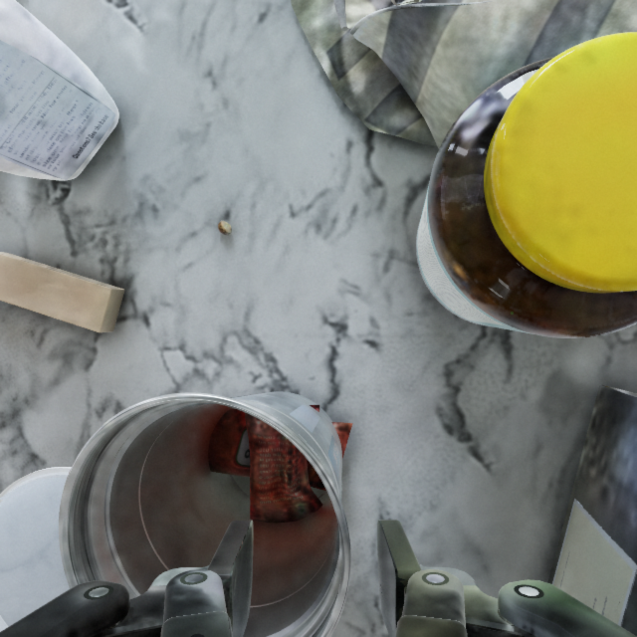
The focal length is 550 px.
Estimate the camera's range to the wooden block located at (52, 296).
1) 14 cm 2) 30 cm
2
Is the surface at (117, 131) nearer the camera than the surface at (581, 569), or is it the reverse?
1) the surface at (581, 569) 2) the surface at (117, 131)
1
From the camera, how far is the surface at (123, 534)?
1) 20 cm 2) 45 cm 3) 14 cm 4) 30 cm
1
does the camera sit more than 51 cm from the surface at (241, 479)
1) No 2) Yes
1
